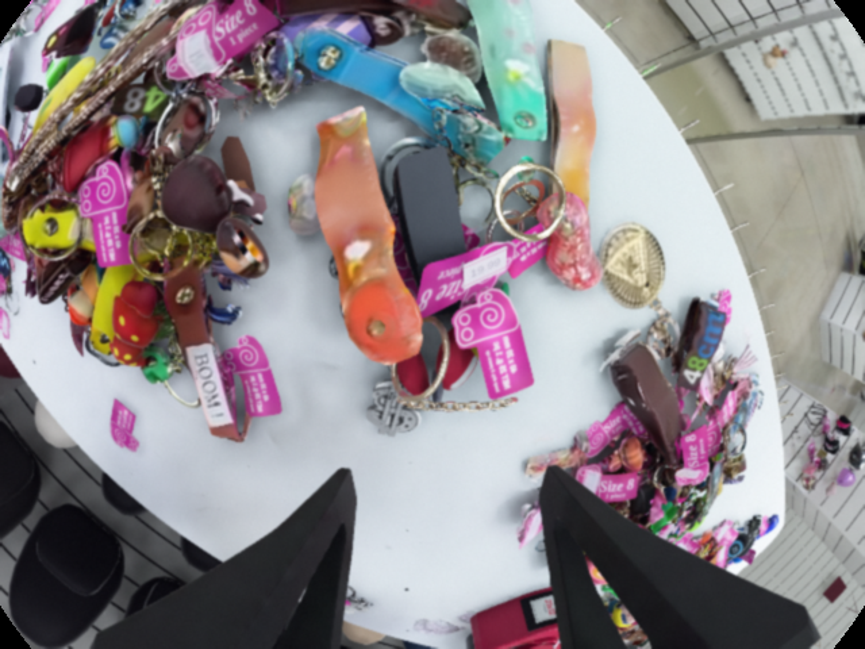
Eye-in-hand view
How far do the arm's fingertips sit from the keychain at [439, 239], in mm? Tell me briefly. 87 mm, roughly.
If I want the fingers aimed exactly at the orange strap keychain at [364, 227], how do I shift them without going forward, in mm? Tell me briefly. About 28 mm to the left and 61 mm up.
Distance the end effector must still advance to draw level with the mint green strap keychain at [516, 37], in mm? Tell me briefly. 78 mm forward.
The mint green strap keychain at [516, 37]: left or right of the hand? Tell me briefly. Right, as far as I can tell.
Q: how far are the fingertips from the point at [252, 261], in mm? Tell me briefly. Around 101 mm to the point at [252, 261].
Robot self-check: advance 110 mm in gripper direction; still short of the orange strap keychain at [364, 227]? no
